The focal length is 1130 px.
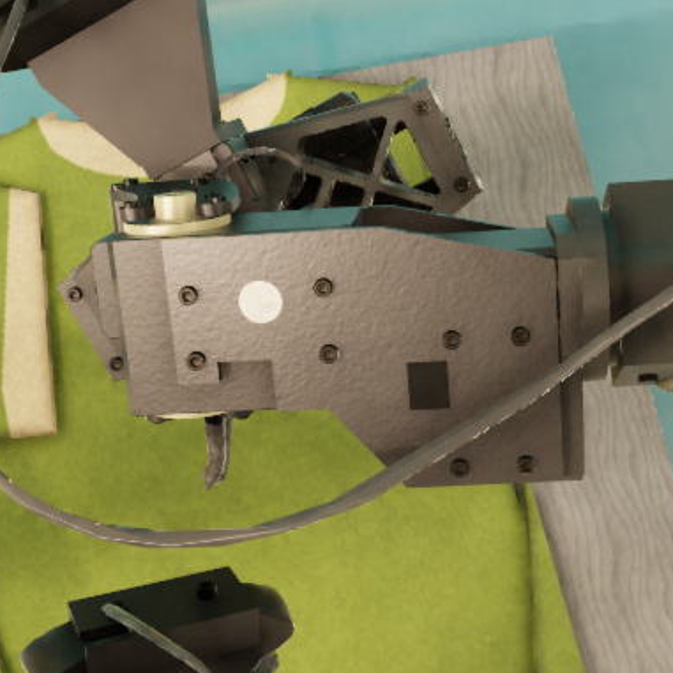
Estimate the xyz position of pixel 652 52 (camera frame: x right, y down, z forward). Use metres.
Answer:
(0.198, -0.178, 0.694)

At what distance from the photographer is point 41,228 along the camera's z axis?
0.544 m

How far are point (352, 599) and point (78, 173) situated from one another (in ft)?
0.793

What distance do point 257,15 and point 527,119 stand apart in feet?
0.705

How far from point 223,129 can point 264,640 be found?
16.9cm

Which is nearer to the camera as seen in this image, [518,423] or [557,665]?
[518,423]

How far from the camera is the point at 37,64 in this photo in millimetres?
349

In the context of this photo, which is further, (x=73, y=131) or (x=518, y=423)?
(x=73, y=131)

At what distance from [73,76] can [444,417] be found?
165 millimetres

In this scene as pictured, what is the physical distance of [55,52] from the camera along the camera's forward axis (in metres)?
0.347

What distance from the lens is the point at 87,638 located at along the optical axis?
362mm

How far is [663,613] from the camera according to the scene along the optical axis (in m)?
0.509

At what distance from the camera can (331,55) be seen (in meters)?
0.693

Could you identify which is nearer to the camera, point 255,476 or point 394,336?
point 394,336

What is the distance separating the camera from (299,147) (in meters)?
0.379

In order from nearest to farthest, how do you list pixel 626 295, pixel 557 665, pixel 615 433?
pixel 626 295, pixel 557 665, pixel 615 433

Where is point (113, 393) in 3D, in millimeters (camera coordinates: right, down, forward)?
(-103, 26, 529)

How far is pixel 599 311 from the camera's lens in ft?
0.838

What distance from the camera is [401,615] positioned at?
1.656 feet

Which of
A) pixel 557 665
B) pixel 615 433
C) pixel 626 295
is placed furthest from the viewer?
pixel 615 433

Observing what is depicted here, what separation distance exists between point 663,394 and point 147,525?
306mm

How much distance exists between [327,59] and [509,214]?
0.197 m

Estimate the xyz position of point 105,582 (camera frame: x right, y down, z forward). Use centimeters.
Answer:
(-10.3, 10.9, 50.9)
